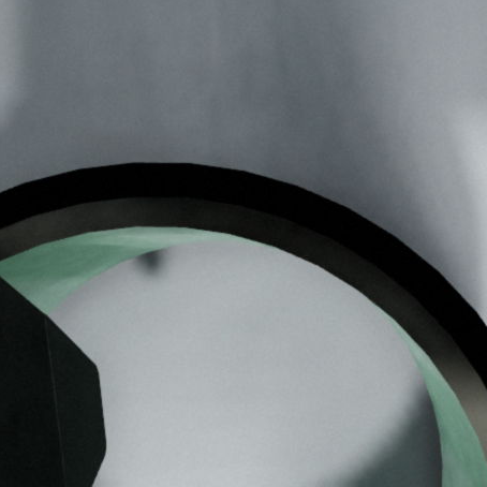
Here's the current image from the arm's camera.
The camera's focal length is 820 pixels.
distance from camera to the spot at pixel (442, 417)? 4.7in.
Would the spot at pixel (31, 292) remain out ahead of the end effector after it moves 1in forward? No.
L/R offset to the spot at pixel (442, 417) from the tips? 0.5in to the right.
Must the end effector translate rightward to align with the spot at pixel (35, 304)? No.
